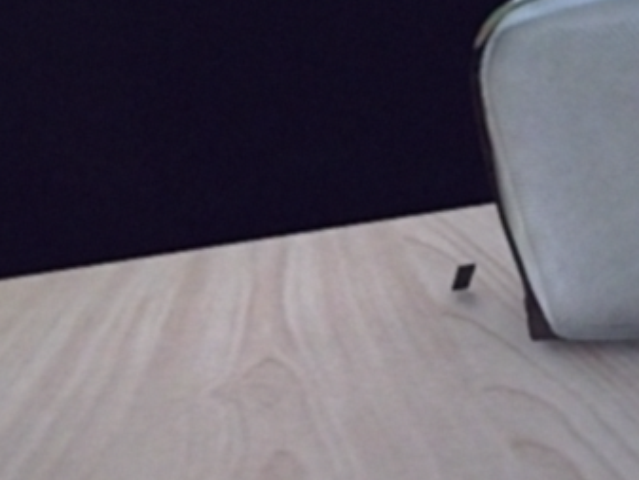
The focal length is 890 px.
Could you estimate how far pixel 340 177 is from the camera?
4.725ft

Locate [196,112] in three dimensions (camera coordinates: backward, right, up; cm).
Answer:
(-134.4, -18.6, 18.7)

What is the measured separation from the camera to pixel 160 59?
1328 mm

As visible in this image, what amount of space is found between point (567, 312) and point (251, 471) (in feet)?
0.346

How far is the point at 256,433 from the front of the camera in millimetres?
235

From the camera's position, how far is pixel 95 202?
1287 millimetres

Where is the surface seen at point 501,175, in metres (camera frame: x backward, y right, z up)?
(-0.257, 0.051, 0.018)

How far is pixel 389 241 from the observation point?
0.411 metres

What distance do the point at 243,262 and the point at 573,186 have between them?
0.197 meters

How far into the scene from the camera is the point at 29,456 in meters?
0.240

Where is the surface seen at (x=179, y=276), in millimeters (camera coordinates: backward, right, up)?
(-407, -65, -17)

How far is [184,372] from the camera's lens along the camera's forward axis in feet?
0.940

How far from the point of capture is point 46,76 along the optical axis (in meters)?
1.243

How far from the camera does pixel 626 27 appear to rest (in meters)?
0.228

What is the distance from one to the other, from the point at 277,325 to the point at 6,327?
127 millimetres
